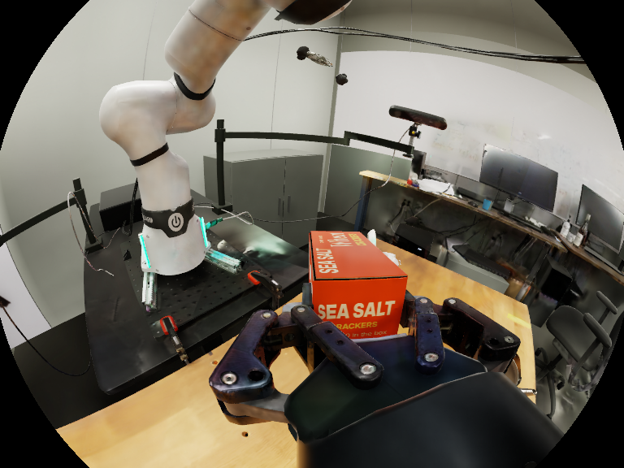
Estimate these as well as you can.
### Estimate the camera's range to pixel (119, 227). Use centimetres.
Approximately 63.7 centimetres.

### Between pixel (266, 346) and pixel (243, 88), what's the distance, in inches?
They're about 76.9 inches apart.

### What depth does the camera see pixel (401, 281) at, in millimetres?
126 millimetres from the camera.

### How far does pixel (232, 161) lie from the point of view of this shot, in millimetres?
That's 1254 millimetres.

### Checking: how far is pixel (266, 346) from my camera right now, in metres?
Maybe 0.109 metres.

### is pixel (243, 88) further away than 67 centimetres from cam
yes

